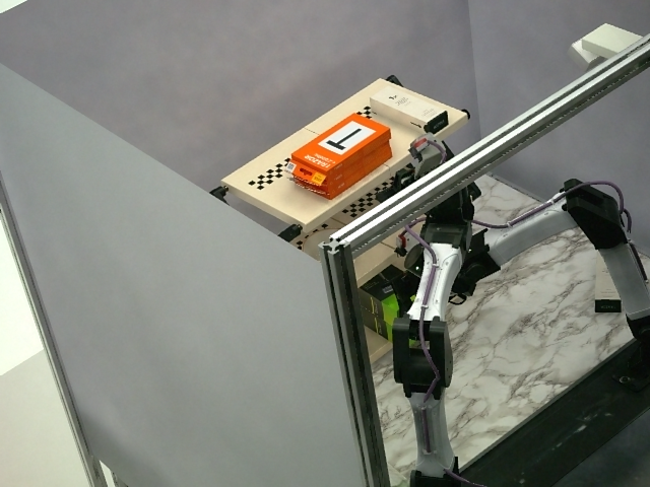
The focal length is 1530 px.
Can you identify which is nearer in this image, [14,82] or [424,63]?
[14,82]

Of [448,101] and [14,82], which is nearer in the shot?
[14,82]

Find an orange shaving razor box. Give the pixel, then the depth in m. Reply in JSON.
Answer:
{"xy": [374, 153], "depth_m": 2.972}

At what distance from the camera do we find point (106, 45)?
286.3cm

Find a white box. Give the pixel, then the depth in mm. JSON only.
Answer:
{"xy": [409, 107], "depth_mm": 3090}

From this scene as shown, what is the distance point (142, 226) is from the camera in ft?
7.901

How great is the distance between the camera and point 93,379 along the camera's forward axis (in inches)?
118.72

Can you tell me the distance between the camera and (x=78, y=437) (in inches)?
128.01

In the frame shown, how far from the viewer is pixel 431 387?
2.589 meters

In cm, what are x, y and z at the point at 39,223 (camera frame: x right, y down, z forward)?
(-52.4, -3.6, 279.7)

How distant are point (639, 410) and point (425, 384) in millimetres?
592

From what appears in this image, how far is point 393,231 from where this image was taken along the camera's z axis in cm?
194.1

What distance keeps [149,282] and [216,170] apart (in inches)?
28.27

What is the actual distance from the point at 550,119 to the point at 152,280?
759mm

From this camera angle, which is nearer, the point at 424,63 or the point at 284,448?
the point at 284,448

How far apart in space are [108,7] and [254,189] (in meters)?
0.454

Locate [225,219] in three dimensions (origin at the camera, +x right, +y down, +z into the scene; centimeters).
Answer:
(-14.0, -3.4, 215.2)

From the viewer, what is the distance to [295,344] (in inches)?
85.78

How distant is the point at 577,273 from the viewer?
334.3cm
